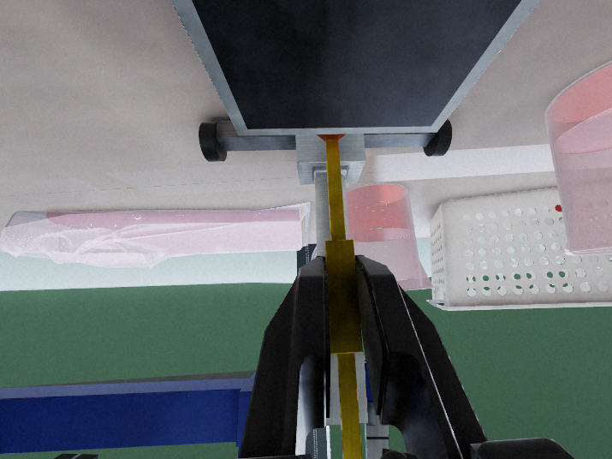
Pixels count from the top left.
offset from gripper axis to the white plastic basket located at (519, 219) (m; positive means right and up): [0.24, -0.08]
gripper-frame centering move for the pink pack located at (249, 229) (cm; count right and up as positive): [-11, -12]
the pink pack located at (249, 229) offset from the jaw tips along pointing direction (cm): 26
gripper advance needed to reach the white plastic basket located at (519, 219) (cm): 19
